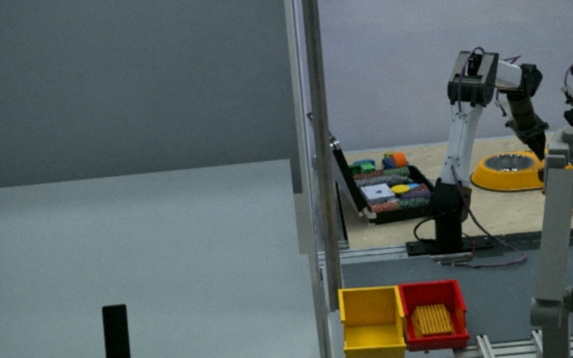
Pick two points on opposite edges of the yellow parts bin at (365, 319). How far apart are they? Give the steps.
True size: about 11.8 cm
Edges: (342, 325), (402, 321)
Size in pixels = sqrt((402 - 342)^2 + (325 - 321)^2) = 60 px
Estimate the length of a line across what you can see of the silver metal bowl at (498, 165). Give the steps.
True size: about 13.5 cm
Edges: (483, 162), (534, 162)
Size in pixels = 534 - 483 = 51 px
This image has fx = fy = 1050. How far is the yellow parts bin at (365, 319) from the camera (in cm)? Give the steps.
Depth = focal length * true size / size in pixels = 1050 * 11.8 / 60 = 206.5 cm
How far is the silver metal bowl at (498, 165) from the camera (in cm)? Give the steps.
Depth = focal length * true size / size in pixels = 1050 * 13.5 / 51 = 277.9 cm
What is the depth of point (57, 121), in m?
3.170
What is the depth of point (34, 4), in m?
3.047
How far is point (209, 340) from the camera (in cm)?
216.7
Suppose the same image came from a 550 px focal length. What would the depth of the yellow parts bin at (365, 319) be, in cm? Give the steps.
Depth = focal length * true size / size in pixels = 550 * 11.8 / 60 = 108.2 cm
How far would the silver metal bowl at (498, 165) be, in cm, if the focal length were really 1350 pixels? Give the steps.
Depth = focal length * true size / size in pixels = 1350 * 13.5 / 51 = 357.4 cm
